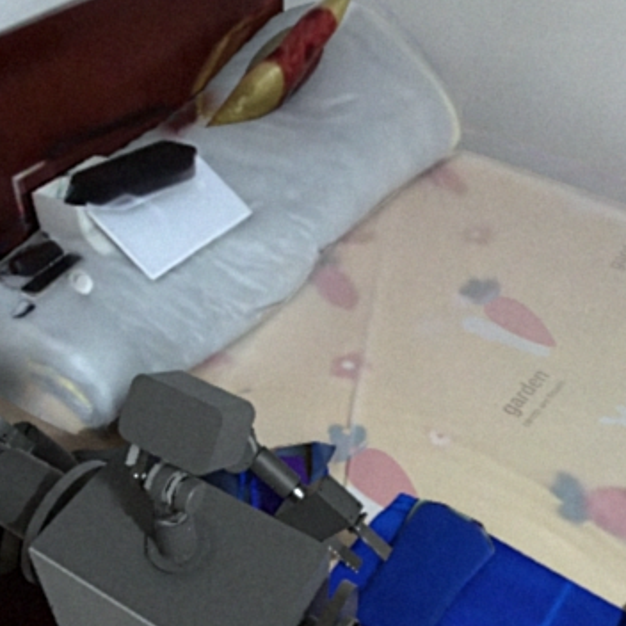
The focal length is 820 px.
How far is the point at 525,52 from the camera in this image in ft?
9.049

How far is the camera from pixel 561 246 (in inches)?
87.66

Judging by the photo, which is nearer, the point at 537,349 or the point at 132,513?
the point at 132,513

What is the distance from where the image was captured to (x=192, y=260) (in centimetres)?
191.4

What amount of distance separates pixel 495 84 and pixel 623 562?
184.4 cm

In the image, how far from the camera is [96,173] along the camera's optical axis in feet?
6.399

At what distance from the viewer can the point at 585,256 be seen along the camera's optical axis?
2.196 m

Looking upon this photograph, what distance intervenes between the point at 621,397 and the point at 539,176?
2.814ft

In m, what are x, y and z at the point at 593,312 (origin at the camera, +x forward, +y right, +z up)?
(2.046, 0.679, 0.005)

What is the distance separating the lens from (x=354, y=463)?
1.695m

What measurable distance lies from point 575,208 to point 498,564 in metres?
1.185

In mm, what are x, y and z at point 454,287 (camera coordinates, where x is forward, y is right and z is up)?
(2103, 355, 68)

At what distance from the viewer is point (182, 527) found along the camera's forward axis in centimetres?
83.8

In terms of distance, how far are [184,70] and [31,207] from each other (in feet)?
2.064

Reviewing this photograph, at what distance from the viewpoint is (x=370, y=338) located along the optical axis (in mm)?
1955

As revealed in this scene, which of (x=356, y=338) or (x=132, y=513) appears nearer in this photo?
(x=132, y=513)

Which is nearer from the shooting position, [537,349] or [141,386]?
[141,386]
